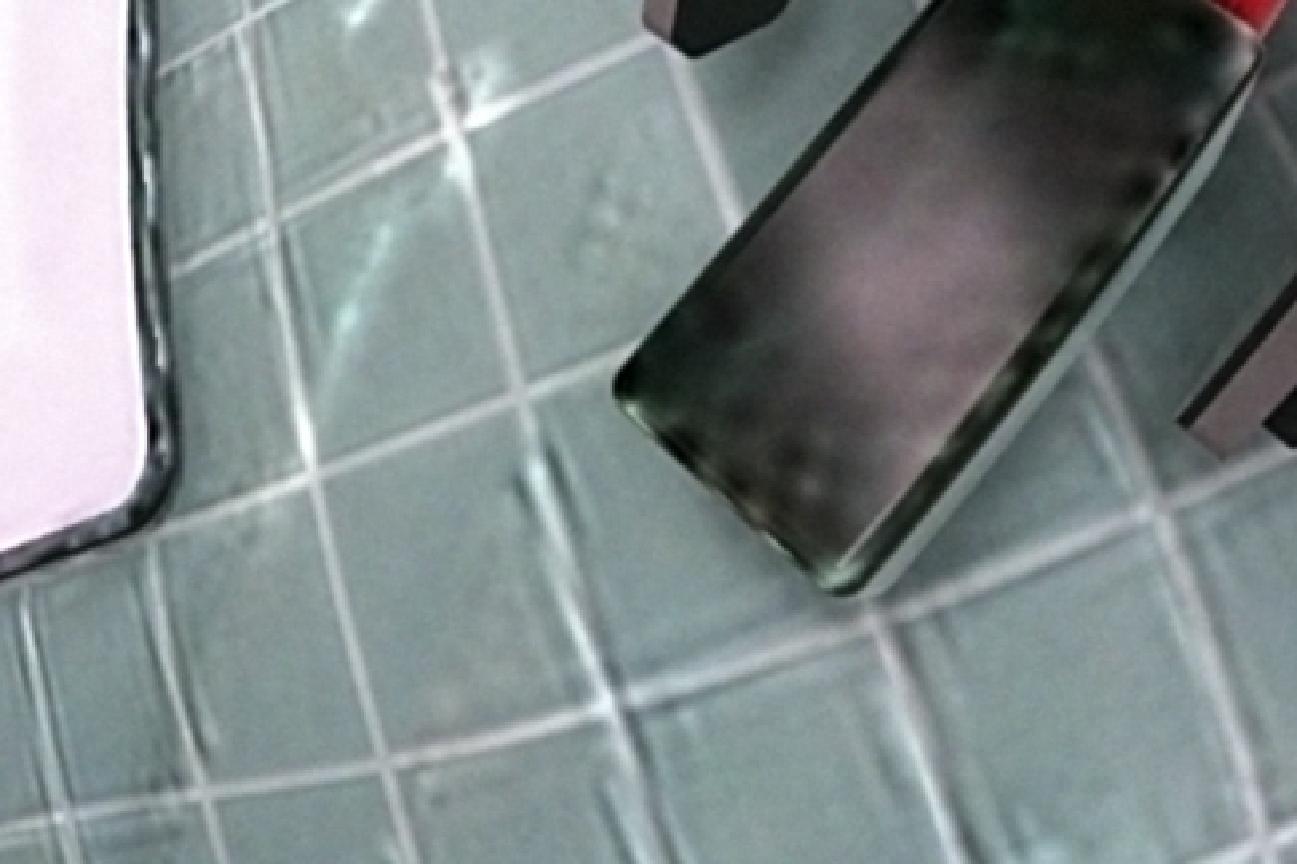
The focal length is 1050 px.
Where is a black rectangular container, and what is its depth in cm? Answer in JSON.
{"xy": [814, 357], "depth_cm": 10.5}
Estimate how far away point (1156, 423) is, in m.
0.126
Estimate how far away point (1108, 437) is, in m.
0.127
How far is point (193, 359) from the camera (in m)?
0.173
